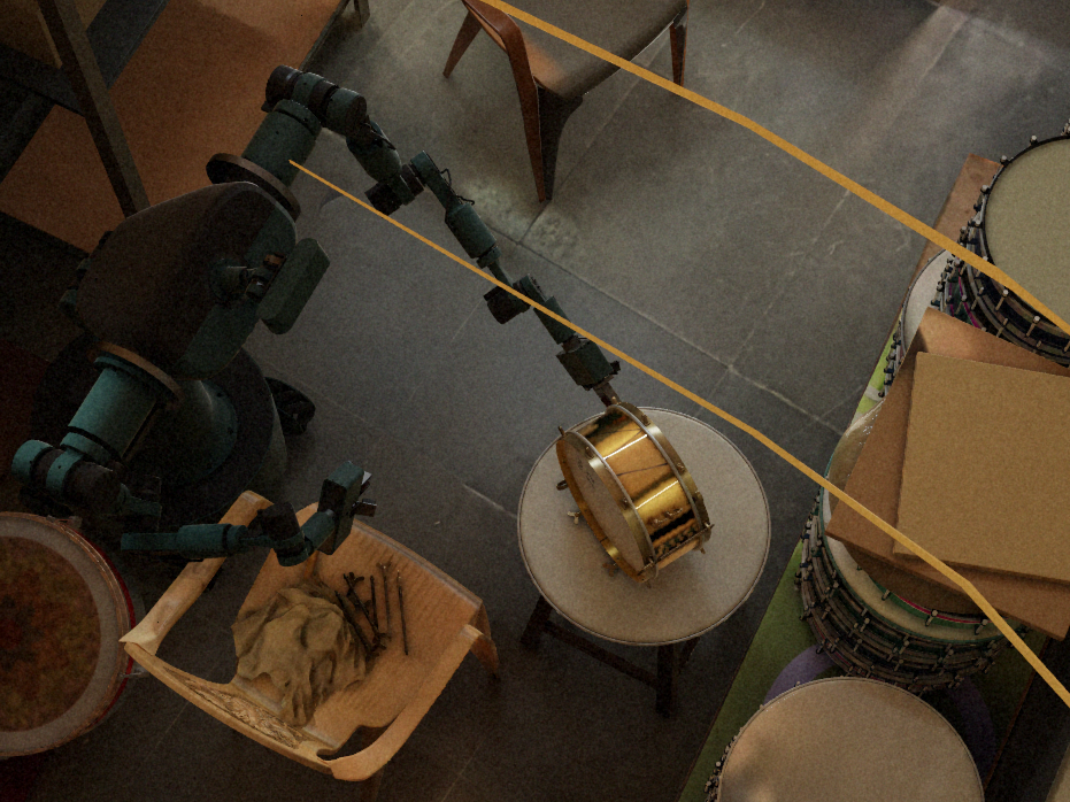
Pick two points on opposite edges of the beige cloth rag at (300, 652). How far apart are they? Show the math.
True size ≈ 21.9 cm
Opposite edges: (265, 605), (333, 695)
Size in pixels = sqrt((333 - 265)^2 + (695 - 605)^2) = 113 px
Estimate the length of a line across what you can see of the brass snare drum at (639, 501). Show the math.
True size ≈ 29.9 cm
Opposite edges: (583, 426), (680, 555)
Size in pixels = sqrt((680 - 583)^2 + (555 - 426)^2) = 161 px
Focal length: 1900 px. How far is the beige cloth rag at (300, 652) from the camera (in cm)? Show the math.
Depth = focal length * true size / size in pixels = 1900 * 21.9 / 113 = 368.2 cm
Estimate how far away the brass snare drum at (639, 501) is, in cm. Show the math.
Depth = focal length * true size / size in pixels = 1900 * 29.9 / 161 = 352.9 cm
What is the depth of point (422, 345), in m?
4.320
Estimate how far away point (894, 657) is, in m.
3.796
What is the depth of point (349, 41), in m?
4.527
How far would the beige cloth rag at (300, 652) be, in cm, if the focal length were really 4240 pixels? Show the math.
Depth = focal length * true size / size in pixels = 4240 * 21.9 / 113 = 821.7 cm
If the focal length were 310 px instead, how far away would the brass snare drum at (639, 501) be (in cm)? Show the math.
Depth = focal length * true size / size in pixels = 310 * 29.9 / 161 = 57.6 cm
